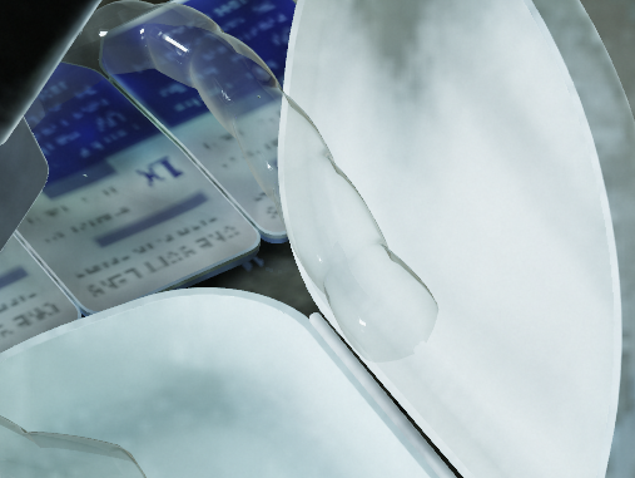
Based on this photo, what's the distance between the spot at (x=228, y=286) and the spot at (x=67, y=223)? Use cm.
2.3 cm
From the camera, how far is the spot at (x=67, y=223)? Use cm.
61.2 cm
Depth reading at the spot at (x=578, y=49)? Use cm.
51.0 cm
Guess how far the spot at (x=228, y=286) is from the lens. Use cm.
61.2 cm
How much is the distance from the spot at (x=537, y=402) to the spot at (x=407, y=444)? Use cm.
2.2 cm
